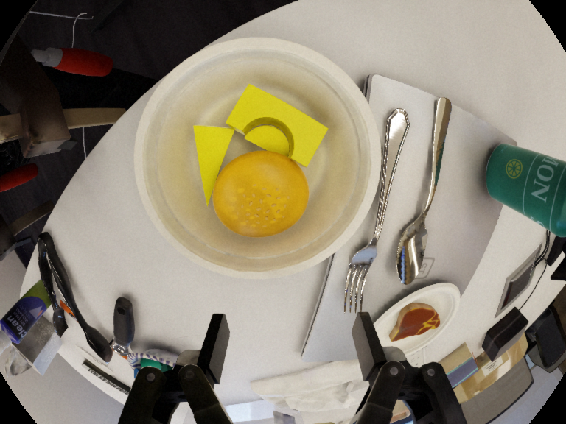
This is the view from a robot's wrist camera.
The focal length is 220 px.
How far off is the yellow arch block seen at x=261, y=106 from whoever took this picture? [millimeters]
131 millimeters
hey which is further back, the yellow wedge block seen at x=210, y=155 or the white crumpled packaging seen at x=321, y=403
the white crumpled packaging
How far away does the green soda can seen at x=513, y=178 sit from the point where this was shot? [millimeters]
126 millimeters
